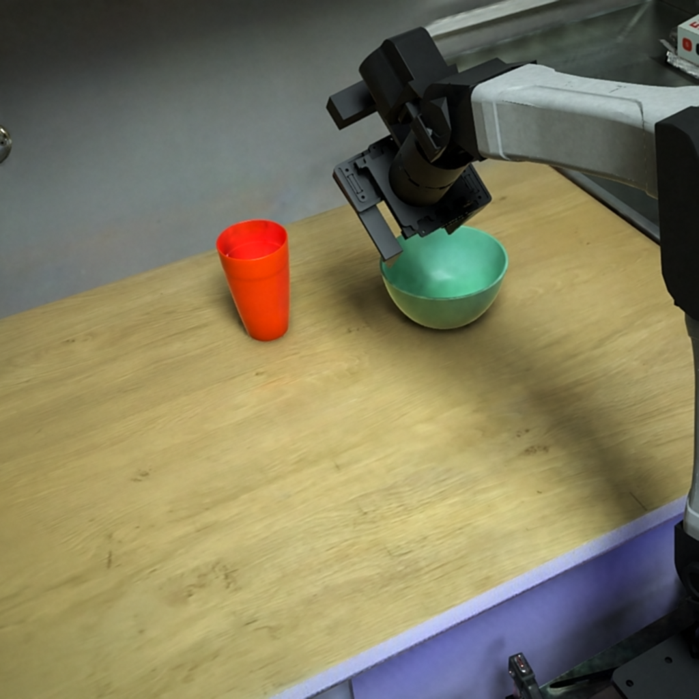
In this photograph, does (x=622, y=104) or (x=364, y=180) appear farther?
(x=364, y=180)

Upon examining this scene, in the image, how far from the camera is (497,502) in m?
0.900

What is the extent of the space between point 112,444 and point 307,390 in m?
0.221

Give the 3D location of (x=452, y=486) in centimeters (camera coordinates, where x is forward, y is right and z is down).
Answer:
(92.0, 10.2, 13.6)

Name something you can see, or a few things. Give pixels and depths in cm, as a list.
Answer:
- red cup (262,263): 101.9 cm

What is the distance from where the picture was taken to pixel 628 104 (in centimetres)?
57.3

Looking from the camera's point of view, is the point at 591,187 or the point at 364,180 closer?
the point at 364,180

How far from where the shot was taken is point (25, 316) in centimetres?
119.0

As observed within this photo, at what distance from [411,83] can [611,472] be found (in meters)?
0.431

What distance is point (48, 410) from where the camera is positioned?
105.2 centimetres

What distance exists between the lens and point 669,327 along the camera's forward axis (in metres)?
1.070

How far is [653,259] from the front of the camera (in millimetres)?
1171

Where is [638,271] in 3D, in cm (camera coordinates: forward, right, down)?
(115.5, 36.1, -9.8)

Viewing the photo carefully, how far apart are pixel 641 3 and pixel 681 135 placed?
57.29 inches

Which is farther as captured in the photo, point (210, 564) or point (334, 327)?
point (334, 327)

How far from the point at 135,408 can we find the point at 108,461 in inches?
3.17

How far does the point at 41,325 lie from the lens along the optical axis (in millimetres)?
1173

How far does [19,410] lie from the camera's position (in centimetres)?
105.6
